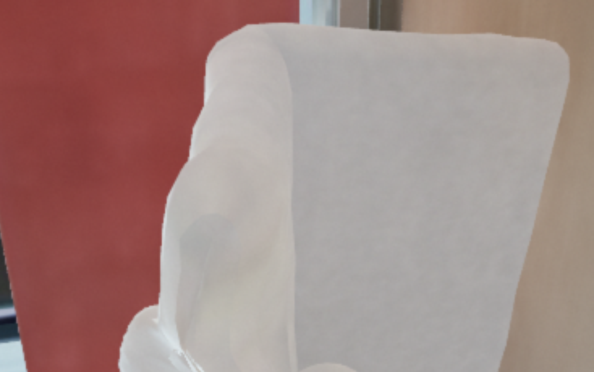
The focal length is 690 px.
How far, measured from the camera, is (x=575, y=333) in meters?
0.43

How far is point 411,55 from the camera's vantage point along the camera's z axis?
15.6 centimetres

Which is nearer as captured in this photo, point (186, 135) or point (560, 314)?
point (560, 314)

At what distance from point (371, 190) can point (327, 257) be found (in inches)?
0.76

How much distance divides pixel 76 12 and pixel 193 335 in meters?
0.57

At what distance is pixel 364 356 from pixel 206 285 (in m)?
0.12

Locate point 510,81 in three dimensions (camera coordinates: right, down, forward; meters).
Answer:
(0.049, -0.024, 0.168)

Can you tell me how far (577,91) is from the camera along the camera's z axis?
400 millimetres

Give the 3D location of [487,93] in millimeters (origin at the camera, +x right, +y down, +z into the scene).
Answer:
(44, -22, 166)

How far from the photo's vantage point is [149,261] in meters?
0.71

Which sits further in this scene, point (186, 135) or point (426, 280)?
point (186, 135)

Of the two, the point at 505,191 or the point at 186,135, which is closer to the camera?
the point at 505,191

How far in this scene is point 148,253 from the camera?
710 mm

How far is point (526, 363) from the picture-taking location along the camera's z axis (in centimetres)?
48.7

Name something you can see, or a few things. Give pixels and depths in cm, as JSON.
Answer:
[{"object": "folded white towel", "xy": [415, 183], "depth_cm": 17.0}]

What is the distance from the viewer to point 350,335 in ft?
0.60

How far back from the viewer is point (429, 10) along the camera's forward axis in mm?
558

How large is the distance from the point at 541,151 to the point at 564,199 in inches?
10.18
